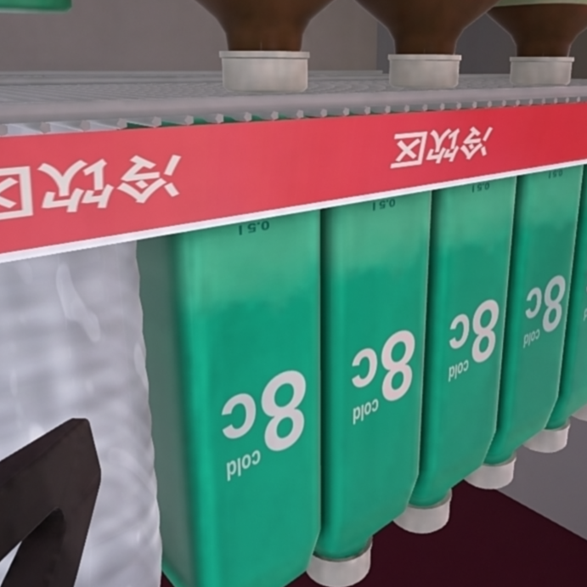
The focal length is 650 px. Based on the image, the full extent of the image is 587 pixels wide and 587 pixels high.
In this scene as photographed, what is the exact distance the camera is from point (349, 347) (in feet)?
0.799

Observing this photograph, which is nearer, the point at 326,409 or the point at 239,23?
the point at 239,23

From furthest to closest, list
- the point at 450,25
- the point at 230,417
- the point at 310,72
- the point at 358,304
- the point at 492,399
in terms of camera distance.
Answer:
the point at 310,72 > the point at 492,399 > the point at 450,25 > the point at 358,304 > the point at 230,417

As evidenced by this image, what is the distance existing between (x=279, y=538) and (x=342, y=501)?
0.100 feet

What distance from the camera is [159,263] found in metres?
0.204

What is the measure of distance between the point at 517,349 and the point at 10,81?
31.3 cm

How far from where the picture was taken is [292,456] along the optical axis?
0.789 feet

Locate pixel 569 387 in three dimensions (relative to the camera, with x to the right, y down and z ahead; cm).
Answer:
(15.4, 5.3, 35.8)

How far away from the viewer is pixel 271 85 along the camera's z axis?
0.225 m

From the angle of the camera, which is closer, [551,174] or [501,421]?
[551,174]

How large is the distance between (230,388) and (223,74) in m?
0.111

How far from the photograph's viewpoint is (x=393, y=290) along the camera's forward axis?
0.250 metres

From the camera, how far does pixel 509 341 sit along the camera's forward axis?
0.311 metres

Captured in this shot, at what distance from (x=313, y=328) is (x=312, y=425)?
0.038 metres

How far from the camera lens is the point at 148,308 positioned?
219 millimetres

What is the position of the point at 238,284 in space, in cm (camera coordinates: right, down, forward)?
(-1.7, -0.3, 20.6)

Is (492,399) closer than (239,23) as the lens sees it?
No

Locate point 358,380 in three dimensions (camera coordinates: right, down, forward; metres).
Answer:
(0.025, 0.033, 0.251)

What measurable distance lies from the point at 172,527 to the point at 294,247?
0.110 metres

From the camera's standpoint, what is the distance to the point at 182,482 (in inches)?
8.88

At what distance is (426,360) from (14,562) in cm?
20.1

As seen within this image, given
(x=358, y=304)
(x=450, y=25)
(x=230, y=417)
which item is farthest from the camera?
(x=450, y=25)

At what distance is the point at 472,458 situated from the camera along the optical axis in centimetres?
31.7
